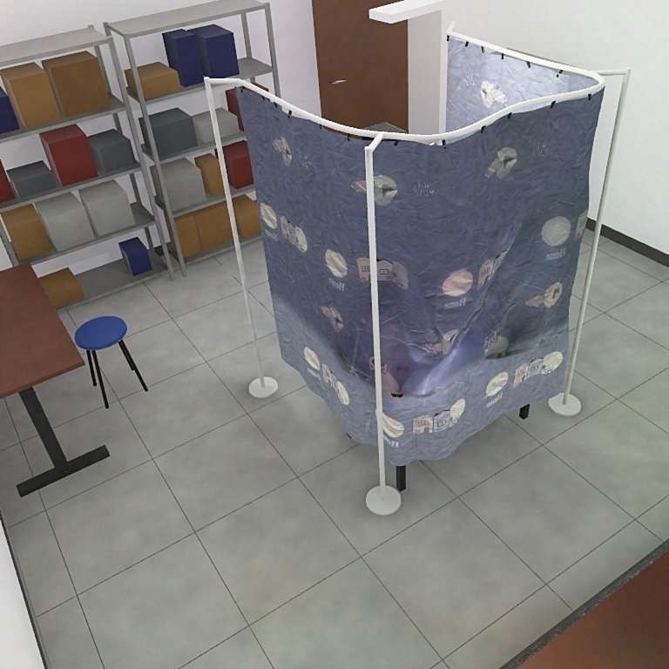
- How far does the spot at pixel (666, 420) sit from the booth curtain @ (514, 318)?
- Approximately 1.30m.
- Looking at this photo, what's the depth of the spot at pixel (666, 420)?
- Depth: 3.78m.
- How far into the scene is the booth curtain @ (514, 318), counting from the camera?
- The booth curtain @ (514, 318) sits about 3.17m away.
- What's the depth of the spot at pixel (288, 325) in this frame?
- Its depth is about 3.75m.
- Looking at this photo, what's the depth of the spot at pixel (612, 424)?
- The camera is 3.78m from the spot at pixel (612, 424).
